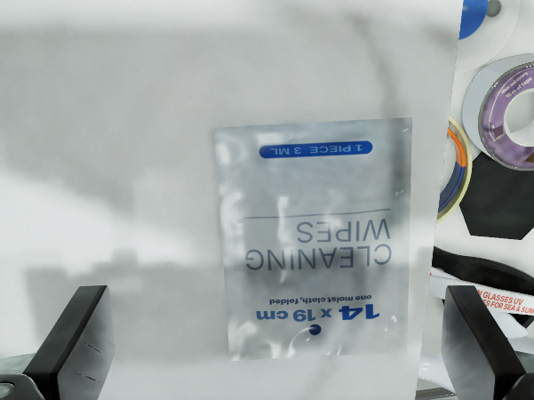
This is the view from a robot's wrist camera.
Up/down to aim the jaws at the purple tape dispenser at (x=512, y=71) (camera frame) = Up.
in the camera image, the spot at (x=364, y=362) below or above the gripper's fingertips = Below.
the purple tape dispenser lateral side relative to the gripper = Right.
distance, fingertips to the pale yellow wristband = 18 centimetres.
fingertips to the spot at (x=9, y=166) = 8 centimetres to the left; 3 centimetres up; 2 centimetres forward.
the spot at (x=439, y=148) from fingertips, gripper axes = 5 centimetres to the right; 4 centimetres up; 2 centimetres forward.
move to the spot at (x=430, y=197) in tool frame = 5 centimetres to the right; 2 centimetres up; 2 centimetres forward.
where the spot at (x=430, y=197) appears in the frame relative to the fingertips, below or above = Above.
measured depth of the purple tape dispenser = 28 centimetres.
